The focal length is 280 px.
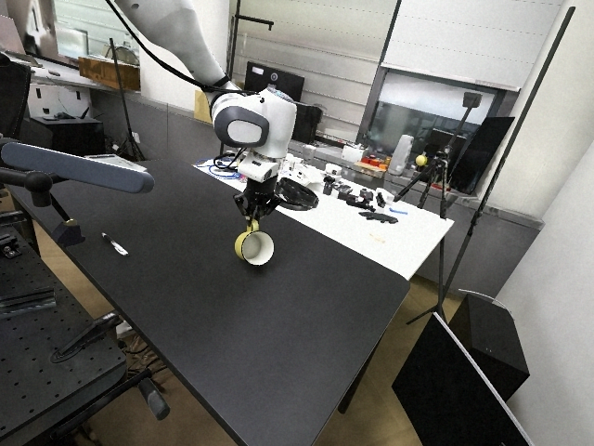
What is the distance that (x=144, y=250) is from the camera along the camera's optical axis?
795mm

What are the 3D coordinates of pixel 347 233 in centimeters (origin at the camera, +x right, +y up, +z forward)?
(21.4, -4.5, 120.6)

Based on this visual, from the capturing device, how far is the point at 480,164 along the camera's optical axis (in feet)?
6.306

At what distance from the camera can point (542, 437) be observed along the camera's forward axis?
111.7cm

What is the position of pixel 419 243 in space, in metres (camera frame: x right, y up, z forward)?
(0.541, -0.093, 1.263)

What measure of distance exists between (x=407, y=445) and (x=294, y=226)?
103.5 cm

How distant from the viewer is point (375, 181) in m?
2.115

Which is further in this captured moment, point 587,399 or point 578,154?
point 578,154

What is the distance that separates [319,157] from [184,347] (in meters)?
1.887

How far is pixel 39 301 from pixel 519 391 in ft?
6.153

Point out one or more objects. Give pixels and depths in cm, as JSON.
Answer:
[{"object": "yellow mug", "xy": [263, 245], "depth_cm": 85.2}, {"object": "coiled black strip", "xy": [311, 198], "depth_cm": 131.8}]

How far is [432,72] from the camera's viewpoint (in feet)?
6.663

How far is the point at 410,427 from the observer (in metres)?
1.259

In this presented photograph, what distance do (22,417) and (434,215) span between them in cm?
175.5

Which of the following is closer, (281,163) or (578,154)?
(281,163)

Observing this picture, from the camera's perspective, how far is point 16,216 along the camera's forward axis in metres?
0.765

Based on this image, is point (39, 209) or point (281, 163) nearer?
point (281, 163)

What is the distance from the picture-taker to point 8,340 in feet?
1.624
